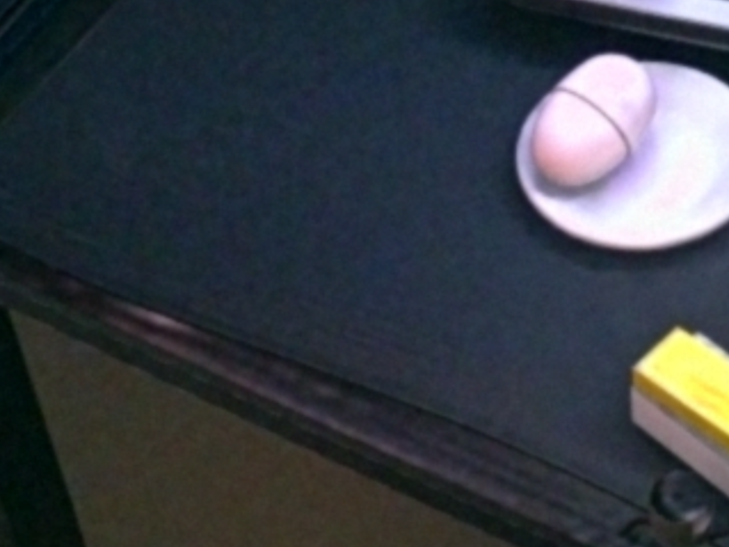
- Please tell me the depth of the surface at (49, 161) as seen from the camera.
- Estimated at 108.4 centimetres.
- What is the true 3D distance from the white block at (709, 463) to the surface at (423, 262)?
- That's roughly 15.4 centimetres.
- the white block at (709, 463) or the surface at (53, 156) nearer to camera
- The nearer one is the white block at (709, 463).
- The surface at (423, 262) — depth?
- Close to 103.1 centimetres.
